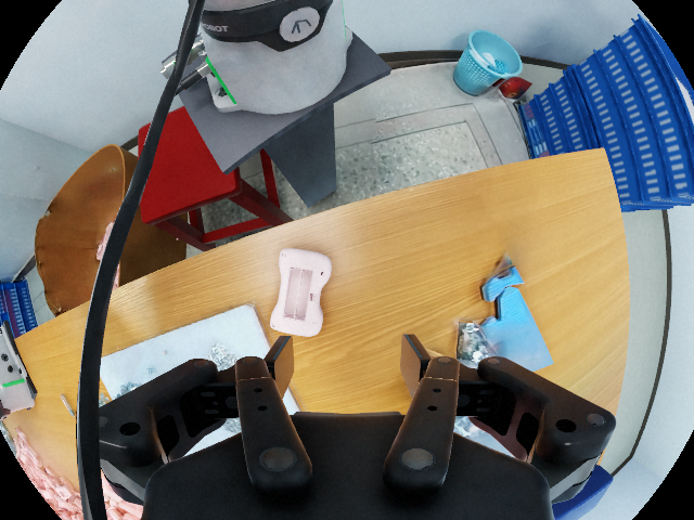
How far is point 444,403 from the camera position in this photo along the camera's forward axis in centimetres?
5.5

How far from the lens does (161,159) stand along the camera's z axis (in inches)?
20.44

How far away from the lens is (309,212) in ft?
3.234

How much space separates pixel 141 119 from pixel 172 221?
0.672m

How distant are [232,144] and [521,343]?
1.304 ft

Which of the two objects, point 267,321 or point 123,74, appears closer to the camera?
point 267,321

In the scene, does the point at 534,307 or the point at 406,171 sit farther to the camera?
the point at 406,171

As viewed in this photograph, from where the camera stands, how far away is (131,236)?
0.608 m

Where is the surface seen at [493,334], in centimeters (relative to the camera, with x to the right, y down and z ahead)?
(16.1, 8.2, 25.4)

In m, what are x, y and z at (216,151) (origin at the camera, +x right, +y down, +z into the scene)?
(-0.143, -0.120, 0.251)

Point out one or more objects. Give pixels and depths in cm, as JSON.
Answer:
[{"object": "pink plastic case", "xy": [304, 309], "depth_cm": 26.4}, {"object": "light blue container", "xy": [476, 60], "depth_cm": 74.7}, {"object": "light blue slab", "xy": [505, 326], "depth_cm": 25.4}]

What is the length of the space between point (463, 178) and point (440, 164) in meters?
0.826

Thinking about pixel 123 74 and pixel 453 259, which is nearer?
pixel 453 259

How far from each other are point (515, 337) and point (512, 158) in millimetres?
1094

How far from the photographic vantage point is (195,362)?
8.4cm

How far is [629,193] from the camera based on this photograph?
0.500 metres

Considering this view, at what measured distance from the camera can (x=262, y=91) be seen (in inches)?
8.49

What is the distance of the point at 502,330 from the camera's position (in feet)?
0.833
